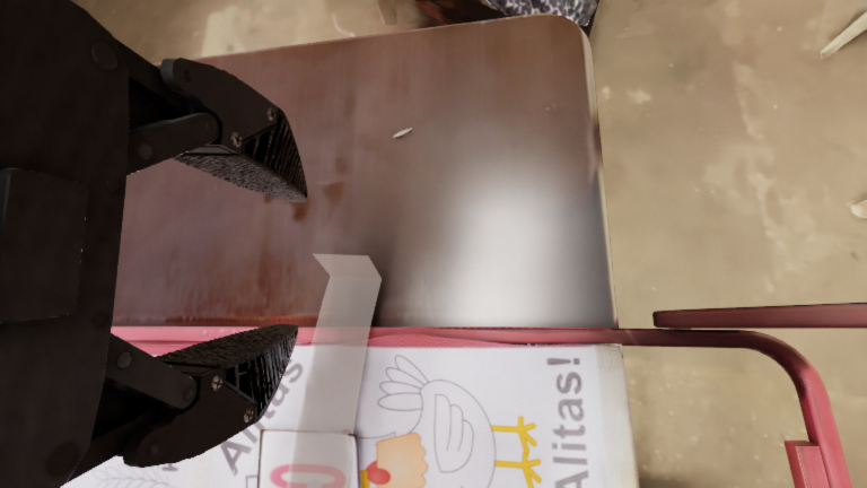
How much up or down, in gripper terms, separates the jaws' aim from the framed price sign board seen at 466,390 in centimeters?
down 9.0

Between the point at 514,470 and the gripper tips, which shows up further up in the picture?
the gripper tips

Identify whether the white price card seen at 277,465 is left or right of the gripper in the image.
left

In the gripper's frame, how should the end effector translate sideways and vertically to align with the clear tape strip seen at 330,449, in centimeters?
left 1.9; down 13.4

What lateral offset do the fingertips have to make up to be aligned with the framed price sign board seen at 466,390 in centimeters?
right 8.1

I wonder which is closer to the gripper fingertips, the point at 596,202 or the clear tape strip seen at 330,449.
clear tape strip seen at 330,449

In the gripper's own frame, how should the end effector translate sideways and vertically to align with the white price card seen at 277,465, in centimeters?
left 6.2; down 15.1

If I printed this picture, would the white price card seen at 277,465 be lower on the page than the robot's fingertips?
yes

